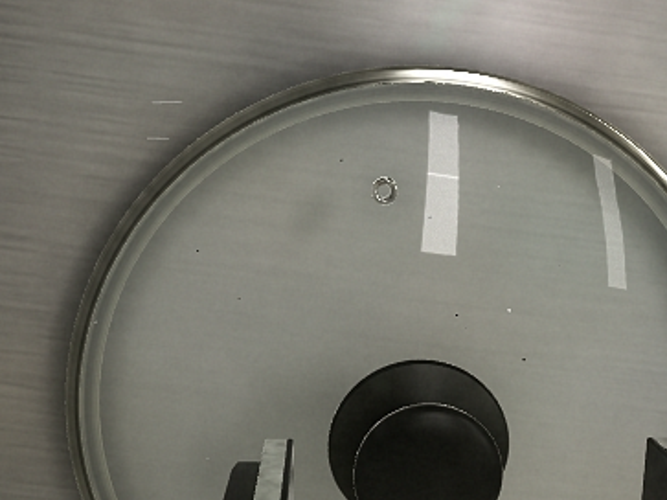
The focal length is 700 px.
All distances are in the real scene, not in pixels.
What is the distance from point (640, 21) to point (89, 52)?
18.4 cm

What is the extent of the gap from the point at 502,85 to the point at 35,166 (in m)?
0.159

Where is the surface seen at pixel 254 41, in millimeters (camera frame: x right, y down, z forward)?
(-26, -69, 237)

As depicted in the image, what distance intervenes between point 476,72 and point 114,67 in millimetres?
120

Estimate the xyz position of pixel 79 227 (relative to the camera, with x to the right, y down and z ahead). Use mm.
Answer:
(-88, -8, 245)

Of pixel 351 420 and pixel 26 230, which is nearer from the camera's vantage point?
pixel 351 420

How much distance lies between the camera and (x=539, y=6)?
237 millimetres

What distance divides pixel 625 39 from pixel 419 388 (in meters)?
0.136

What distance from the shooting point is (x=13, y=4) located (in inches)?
9.18

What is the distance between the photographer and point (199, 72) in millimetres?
238

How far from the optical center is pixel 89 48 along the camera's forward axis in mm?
236

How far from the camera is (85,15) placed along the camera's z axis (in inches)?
9.22

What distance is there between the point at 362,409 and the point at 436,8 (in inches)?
5.25

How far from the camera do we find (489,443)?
20.0cm

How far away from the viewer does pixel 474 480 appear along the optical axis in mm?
200

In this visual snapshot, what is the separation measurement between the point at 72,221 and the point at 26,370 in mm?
58

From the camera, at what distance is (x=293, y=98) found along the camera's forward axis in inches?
8.94

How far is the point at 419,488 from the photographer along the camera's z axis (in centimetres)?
19.9

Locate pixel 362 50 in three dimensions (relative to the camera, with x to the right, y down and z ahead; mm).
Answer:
(10, -67, 238)
